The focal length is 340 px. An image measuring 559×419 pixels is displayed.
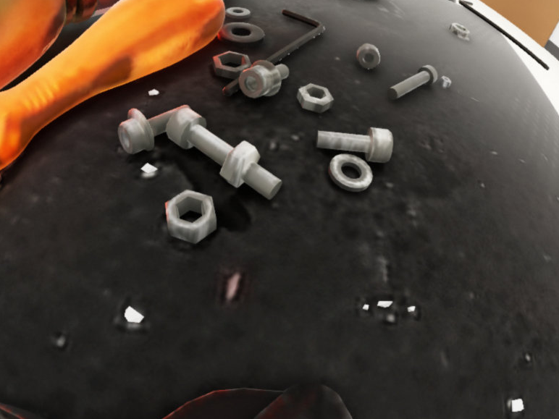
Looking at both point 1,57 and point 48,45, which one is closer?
point 1,57

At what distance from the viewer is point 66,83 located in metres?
0.082

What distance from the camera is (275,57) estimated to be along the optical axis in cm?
11.6

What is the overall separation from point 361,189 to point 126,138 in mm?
64

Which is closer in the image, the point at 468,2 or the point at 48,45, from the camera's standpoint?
the point at 48,45

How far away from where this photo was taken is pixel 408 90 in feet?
0.393

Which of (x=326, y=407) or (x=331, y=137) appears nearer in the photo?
(x=326, y=407)

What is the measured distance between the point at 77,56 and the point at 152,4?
0.030m

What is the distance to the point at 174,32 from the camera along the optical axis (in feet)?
0.323

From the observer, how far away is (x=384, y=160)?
0.093 m

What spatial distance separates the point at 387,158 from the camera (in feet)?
0.300

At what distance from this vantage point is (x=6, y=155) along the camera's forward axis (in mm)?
71

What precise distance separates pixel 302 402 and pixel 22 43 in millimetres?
122

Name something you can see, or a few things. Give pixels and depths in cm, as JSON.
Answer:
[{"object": "orange screwdriver", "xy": [161, 14], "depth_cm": 9.3}, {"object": "silver hex nut", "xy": [188, 231], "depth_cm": 6.9}, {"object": "long silver bolt", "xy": [244, 160], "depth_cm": 7.6}, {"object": "hexagonal ring", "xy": [233, 71], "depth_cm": 10.6}, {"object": "small silver bolt", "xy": [136, 130], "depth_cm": 7.7}]

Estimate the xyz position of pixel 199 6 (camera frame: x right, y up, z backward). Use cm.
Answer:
(-2.8, 7.1, -10.3)

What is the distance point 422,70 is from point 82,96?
132 mm

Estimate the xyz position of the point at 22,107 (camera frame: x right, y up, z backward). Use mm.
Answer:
(-71, 28, -73)

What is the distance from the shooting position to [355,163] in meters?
0.092
